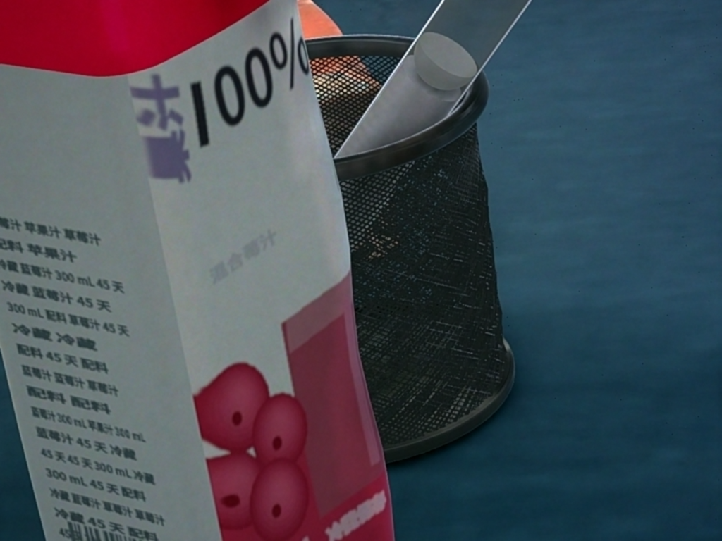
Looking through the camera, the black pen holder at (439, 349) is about 67 cm away.
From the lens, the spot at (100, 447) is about 52 cm away.
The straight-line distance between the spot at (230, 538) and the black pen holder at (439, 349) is 16 cm.
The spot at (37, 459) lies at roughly 54 cm from the camera.
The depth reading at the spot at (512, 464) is 67 cm.
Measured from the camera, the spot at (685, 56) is 90 cm away.
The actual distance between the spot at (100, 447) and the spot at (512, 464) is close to 17 cm.
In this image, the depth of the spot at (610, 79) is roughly 89 cm.
